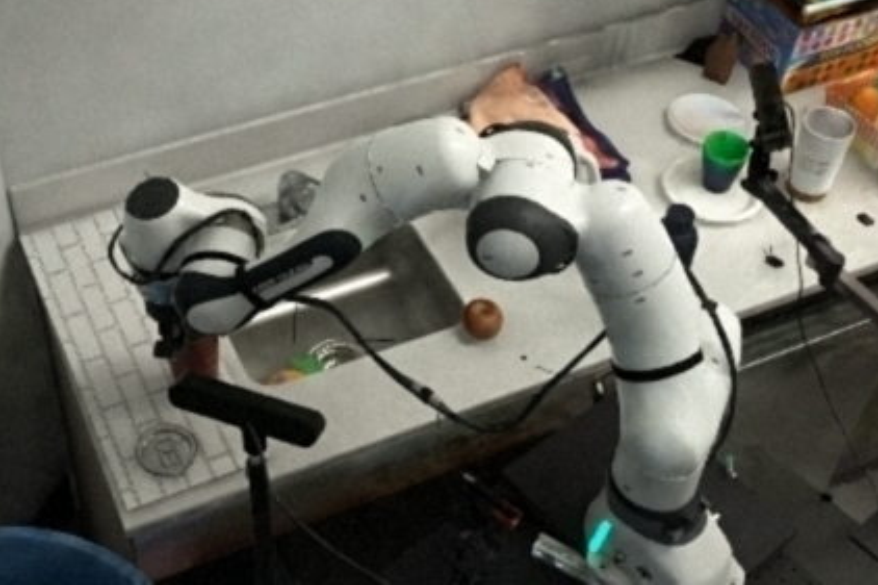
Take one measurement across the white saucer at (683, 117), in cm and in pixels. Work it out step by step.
Physical size ≈ 14.4 cm
Edge pixels: (667, 118), (744, 118)
Size in pixels = 744 − 667 = 77 px
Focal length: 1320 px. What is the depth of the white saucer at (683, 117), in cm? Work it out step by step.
Distance = focal length × physical size / size in pixels = 1320 × 14.4 / 77 = 246.9 cm
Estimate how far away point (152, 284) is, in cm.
169.6
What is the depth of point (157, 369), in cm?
204.5
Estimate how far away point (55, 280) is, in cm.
217.6
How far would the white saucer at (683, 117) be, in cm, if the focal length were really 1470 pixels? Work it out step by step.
Distance = focal length × physical size / size in pixels = 1470 × 14.4 / 77 = 274.9 cm
